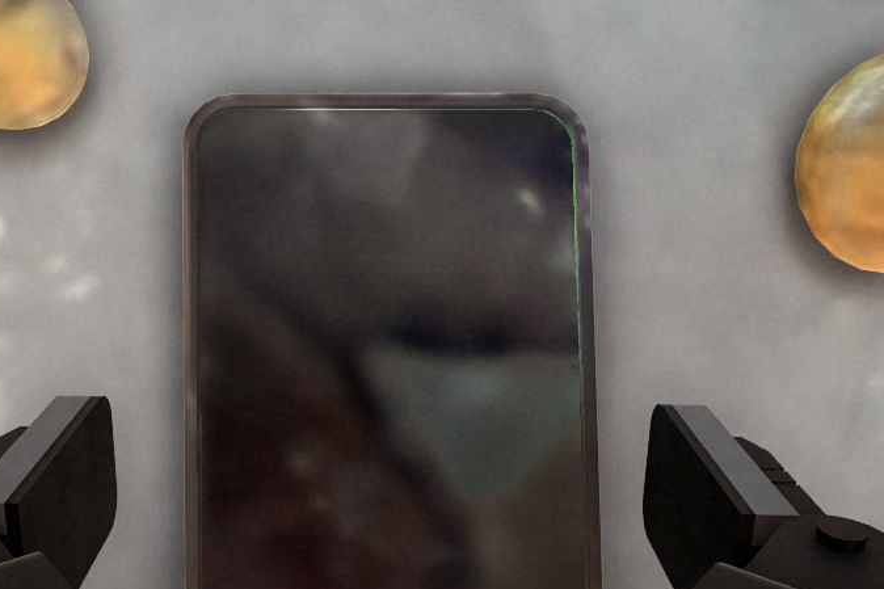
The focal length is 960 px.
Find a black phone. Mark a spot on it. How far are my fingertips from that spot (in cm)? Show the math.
Where the fingertips would meet: pixel (380, 444), depth ≈ 15.2 cm
Black phone: pixel (318, 311), depth ≈ 17.2 cm
Ahead = object depth - fingertip depth = 17.2 - 15.2 = 2.0 cm
Right of the fingertips ≈ -1.1 cm
Down from the fingertips ≈ -2.1 cm
Distance = sqrt(ahead^2 + right^2 + down^2) = sqrt(2.0^2 + (-1.1)^2 + (-2.1)^2) = 3.1 cm
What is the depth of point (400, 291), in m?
0.172
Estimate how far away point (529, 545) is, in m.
0.171
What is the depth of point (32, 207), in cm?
18.3
